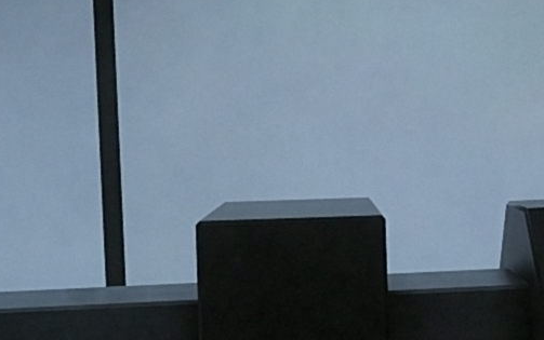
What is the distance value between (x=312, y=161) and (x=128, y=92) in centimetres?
4.2

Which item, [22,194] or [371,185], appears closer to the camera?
[22,194]

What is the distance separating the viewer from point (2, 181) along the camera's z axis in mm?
229

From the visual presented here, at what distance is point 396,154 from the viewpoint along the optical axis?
26.8cm

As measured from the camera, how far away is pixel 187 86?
9.66 inches

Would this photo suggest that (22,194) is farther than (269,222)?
Yes

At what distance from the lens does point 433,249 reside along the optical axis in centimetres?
27.3

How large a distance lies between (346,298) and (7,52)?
0.489 ft

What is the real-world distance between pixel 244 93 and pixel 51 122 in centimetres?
4.0

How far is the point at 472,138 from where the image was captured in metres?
0.278

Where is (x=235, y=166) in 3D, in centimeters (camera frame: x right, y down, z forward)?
(-0.7, -0.1, 25.0)

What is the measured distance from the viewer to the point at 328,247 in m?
0.093

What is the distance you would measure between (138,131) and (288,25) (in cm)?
3.9

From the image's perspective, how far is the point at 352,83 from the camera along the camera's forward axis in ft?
0.863

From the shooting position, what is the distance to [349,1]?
0.263m

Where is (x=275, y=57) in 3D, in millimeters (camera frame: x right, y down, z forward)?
(1, -23, 254)

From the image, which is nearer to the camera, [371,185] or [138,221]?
[138,221]
